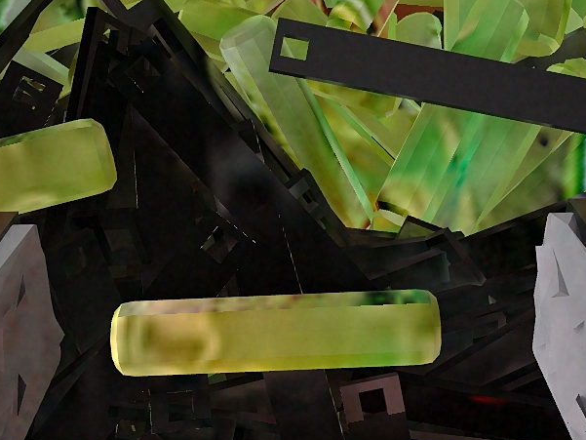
[INFO] estimated 3D distance, the translucent yellow-green bar near x=306, y=317 to the strip near x=375, y=68: 40 mm
[INFO] proximity winner the spot at pixel x=338, y=72 vs the translucent yellow-green bar near x=306, y=317: the translucent yellow-green bar near x=306, y=317
[INFO] camera depth of the spot at pixel x=131, y=257: 102 mm
[INFO] viewer distance to the strip near x=375, y=68: 113 mm
[INFO] measured depth of the spot at pixel x=96, y=371: 102 mm
[INFO] the spot at pixel x=101, y=327 distance from viewpoint: 105 mm
